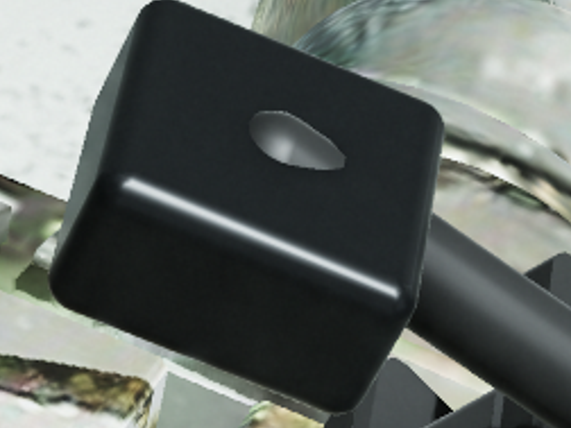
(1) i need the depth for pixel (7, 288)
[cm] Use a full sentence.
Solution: Measured from the camera, pixel (7, 288) is 77.1 centimetres away.
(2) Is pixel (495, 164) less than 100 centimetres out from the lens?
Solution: Yes
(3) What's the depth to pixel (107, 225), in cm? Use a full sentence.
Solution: The z-distance from the camera to pixel (107, 225) is 54.3 centimetres.
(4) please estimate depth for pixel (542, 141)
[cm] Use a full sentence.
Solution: The depth of pixel (542, 141) is 89.7 centimetres.
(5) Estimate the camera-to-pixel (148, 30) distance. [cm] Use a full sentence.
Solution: The distance between the lens and pixel (148, 30) is 56.4 centimetres.
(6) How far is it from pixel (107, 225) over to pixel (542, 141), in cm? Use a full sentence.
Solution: The distance of pixel (107, 225) from pixel (542, 141) is about 36.1 centimetres.
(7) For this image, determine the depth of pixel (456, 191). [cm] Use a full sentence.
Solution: The distance between the lens and pixel (456, 191) is 81.4 centimetres.
